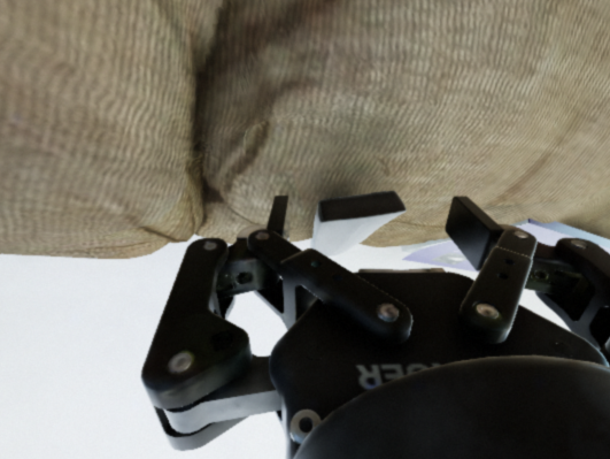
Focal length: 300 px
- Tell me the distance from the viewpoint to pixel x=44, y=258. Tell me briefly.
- Pixel x=44, y=258 appears at a camera distance of 33 cm.
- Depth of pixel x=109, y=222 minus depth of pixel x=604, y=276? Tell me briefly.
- Pixel x=109, y=222 is more remote from the camera than pixel x=604, y=276 by 7 cm.
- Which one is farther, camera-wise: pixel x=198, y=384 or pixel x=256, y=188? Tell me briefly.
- Of pixel x=198, y=384 and pixel x=256, y=188, the one with the larger depth is pixel x=256, y=188.
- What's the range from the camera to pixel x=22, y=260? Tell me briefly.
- The z-distance from the camera to pixel x=22, y=260 is 32 cm.
